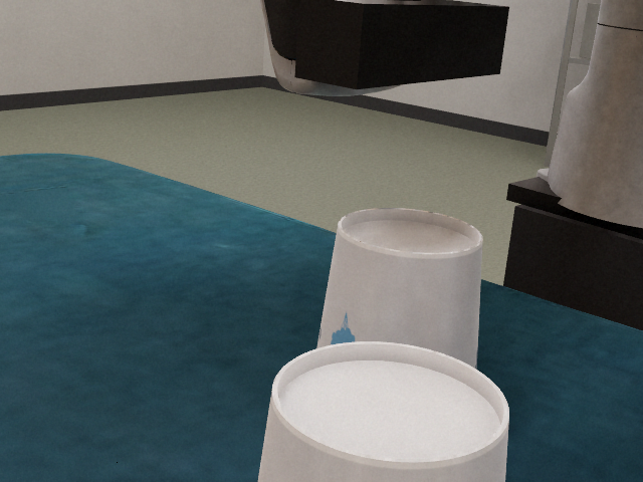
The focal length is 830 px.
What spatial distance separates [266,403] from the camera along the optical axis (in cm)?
34.8

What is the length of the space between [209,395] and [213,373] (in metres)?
0.020

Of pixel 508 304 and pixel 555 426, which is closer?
pixel 555 426

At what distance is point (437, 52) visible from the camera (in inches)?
10.95

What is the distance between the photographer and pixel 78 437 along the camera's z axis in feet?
1.035

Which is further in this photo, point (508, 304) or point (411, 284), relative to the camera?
point (508, 304)

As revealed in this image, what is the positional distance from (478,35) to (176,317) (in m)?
0.214

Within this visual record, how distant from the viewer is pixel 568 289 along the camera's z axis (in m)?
0.655

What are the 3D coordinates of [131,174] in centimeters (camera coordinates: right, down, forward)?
(-15.5, -5.4, 67.9)

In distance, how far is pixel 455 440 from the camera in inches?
7.05

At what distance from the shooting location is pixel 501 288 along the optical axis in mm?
492

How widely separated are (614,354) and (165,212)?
12.63 inches

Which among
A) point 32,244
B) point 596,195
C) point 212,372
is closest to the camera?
point 212,372

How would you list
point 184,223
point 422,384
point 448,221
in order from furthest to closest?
point 184,223 > point 448,221 > point 422,384

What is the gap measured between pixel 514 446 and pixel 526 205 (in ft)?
1.246

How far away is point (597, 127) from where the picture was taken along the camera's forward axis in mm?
628

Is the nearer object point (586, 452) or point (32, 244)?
point (586, 452)

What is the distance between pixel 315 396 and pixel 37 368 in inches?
8.31

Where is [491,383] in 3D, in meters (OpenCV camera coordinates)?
(0.040, 0.034, 0.195)

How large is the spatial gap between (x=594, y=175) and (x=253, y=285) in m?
0.303

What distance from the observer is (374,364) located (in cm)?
21.1

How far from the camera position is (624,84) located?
0.606 metres

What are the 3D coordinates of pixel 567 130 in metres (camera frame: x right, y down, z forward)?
(0.201, -0.091, 0.674)
